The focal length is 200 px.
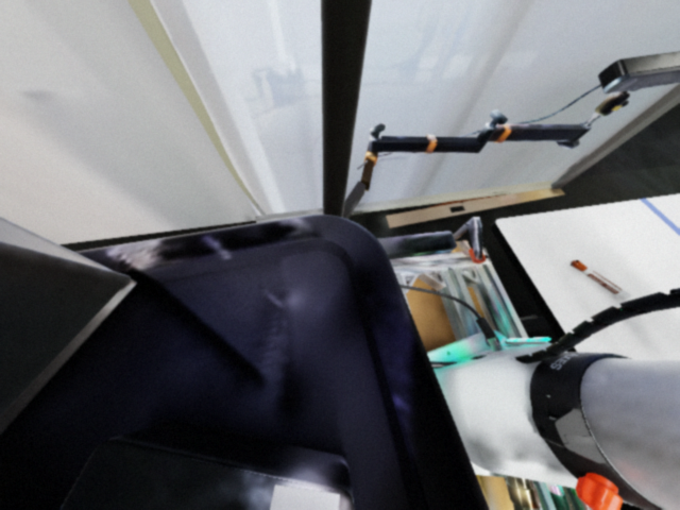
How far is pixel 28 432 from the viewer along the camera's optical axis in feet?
0.520

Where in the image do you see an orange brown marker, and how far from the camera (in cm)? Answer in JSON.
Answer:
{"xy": [612, 288], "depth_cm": 46.3}

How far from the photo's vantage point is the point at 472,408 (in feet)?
0.775

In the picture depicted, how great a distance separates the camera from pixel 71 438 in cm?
15.7

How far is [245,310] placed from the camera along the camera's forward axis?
21.0 centimetres

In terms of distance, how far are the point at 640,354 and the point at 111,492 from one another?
820 millimetres

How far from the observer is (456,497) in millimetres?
130

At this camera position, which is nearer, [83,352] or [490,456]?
[83,352]

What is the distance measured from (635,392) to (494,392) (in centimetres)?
10.6

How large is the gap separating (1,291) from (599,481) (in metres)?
0.424

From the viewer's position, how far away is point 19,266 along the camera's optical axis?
93 millimetres

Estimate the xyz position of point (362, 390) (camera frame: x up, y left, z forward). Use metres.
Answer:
(-0.122, -0.021, 0.177)

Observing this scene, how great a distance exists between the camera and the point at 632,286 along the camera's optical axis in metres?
0.482

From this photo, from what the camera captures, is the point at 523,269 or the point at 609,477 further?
the point at 523,269

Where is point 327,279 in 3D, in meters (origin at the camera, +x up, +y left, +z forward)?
(-0.029, 0.014, 0.230)

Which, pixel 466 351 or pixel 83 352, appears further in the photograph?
pixel 466 351

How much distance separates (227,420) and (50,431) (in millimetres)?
140

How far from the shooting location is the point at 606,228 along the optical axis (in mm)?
558
